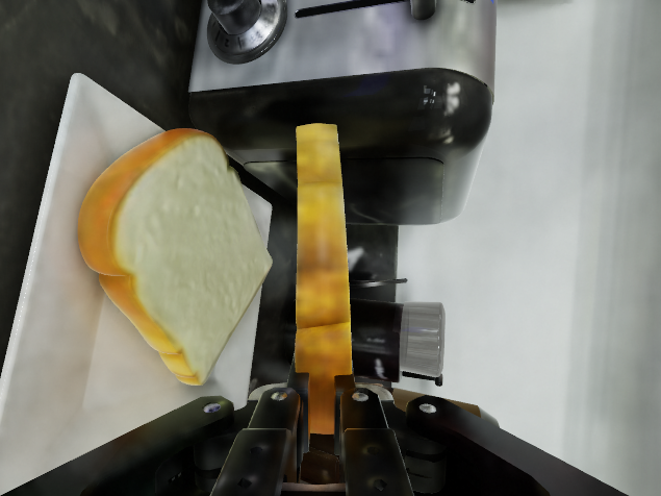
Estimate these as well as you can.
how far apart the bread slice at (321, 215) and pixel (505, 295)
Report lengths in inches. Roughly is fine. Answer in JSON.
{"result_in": 17}
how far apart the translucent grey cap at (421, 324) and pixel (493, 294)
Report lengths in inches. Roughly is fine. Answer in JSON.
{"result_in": 8}
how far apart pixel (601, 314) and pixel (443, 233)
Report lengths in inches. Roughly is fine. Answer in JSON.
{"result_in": 9}
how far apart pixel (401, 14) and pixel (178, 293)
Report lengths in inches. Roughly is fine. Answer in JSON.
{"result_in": 7}
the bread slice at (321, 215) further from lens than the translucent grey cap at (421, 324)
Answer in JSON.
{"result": false}
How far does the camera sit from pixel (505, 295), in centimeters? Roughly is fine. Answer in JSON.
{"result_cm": 50}
